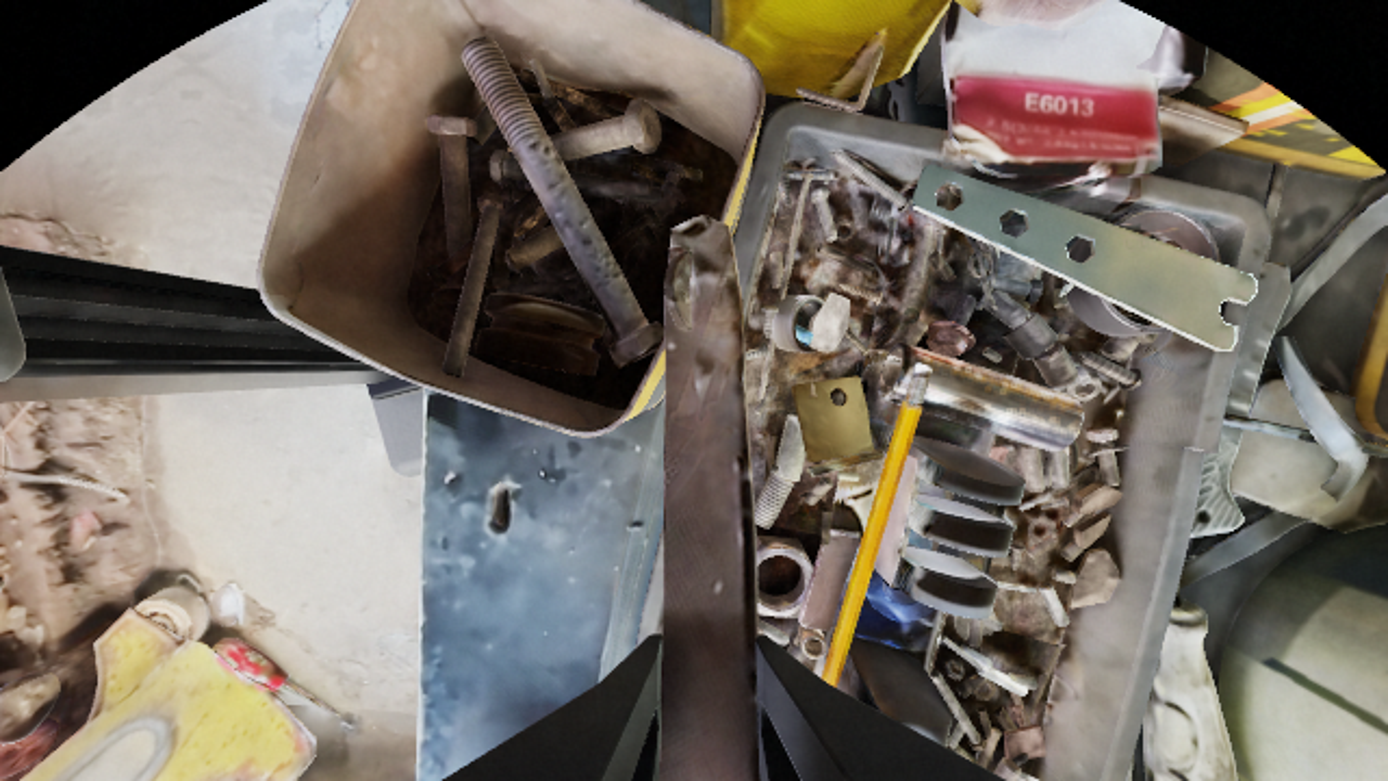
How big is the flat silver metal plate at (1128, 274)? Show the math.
True size ≈ 13.8 cm
Opposite edges: (913, 192), (1218, 306)
Size in pixels = √((1218 - 913)² + (306 - 192)²) = 326 px
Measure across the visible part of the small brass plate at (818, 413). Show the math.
True size ≈ 4.2 cm
Opposite edges: (829, 379), (846, 468)
Size in pixels = √((846 - 829)² + (468 - 379)²) = 91 px
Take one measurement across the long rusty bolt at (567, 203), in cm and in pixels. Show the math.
True size ≈ 13.9 cm
Opposite edges: (482, 36), (644, 355)
Size in pixels = √((644 - 482)² + (355 - 36)²) = 358 px
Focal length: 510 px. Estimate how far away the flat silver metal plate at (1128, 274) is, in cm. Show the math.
Depth = focal length · true size / size in pixels = 510 · 13.8 / 326 = 21.6 cm
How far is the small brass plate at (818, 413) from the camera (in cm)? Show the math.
Depth = focal length · true size / size in pixels = 510 · 4.2 / 91 = 23.5 cm
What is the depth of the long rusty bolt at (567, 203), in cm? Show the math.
Depth = focal length · true size / size in pixels = 510 · 13.9 / 358 = 19.8 cm
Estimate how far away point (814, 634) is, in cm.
24.6
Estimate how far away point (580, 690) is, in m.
0.28
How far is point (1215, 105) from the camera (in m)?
0.23
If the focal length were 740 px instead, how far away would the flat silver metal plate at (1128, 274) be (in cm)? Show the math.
Depth = focal length · true size / size in pixels = 740 · 13.8 / 326 = 31.3 cm
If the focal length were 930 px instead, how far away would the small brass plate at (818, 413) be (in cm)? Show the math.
Depth = focal length · true size / size in pixels = 930 · 4.2 / 91 = 42.9 cm
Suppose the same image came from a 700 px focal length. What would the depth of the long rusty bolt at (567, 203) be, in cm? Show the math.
Depth = focal length · true size / size in pixels = 700 · 13.9 / 358 = 27.2 cm
